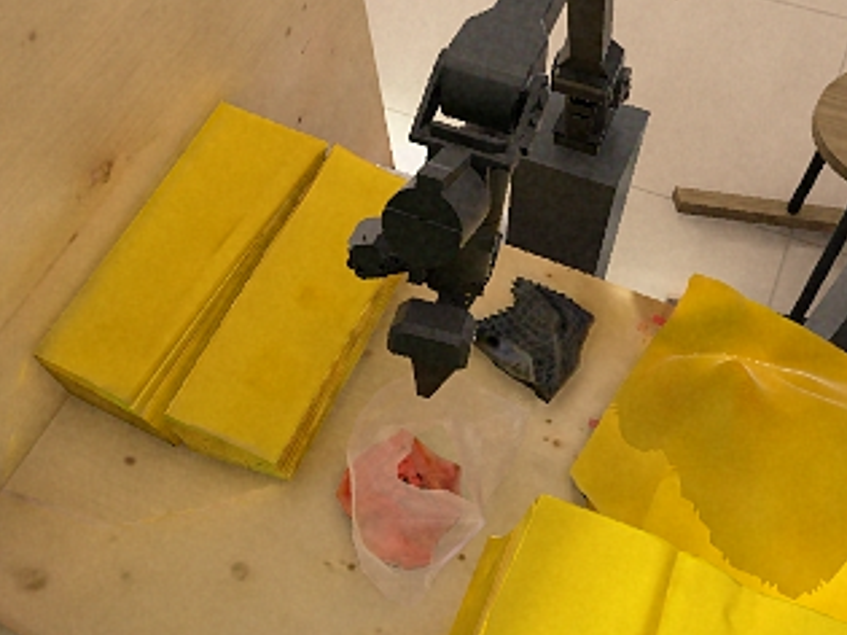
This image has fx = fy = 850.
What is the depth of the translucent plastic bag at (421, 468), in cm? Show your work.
Actual size ≈ 22.1 cm
Edge pixels: (371, 580), (465, 374)
Apparent size = √((465 - 371)² + (580 - 374)²) = 226 px
Depth = focal length · actual size / apparent size = 850 · 22.1 / 226 = 83.1 cm
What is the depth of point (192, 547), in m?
0.861
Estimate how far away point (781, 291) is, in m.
1.463
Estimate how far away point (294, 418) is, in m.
0.831
